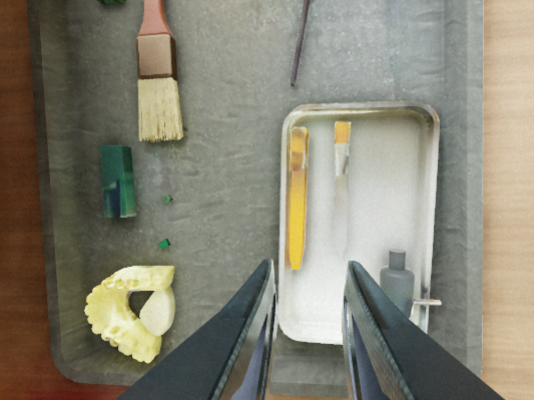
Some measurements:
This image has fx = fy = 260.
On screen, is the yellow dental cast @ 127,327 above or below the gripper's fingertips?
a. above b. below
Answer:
b
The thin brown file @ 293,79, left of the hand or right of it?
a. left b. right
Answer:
a
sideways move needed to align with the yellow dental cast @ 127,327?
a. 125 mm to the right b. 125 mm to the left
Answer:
b
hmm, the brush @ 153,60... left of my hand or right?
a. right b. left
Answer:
b
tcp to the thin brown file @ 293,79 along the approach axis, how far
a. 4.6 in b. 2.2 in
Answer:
a
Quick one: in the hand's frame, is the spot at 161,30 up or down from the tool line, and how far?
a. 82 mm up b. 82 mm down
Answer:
a
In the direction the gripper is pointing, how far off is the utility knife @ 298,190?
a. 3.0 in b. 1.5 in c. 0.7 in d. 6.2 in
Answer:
a
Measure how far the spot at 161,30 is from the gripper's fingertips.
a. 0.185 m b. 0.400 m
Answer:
a
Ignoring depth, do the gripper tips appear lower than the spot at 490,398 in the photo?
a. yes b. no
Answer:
b
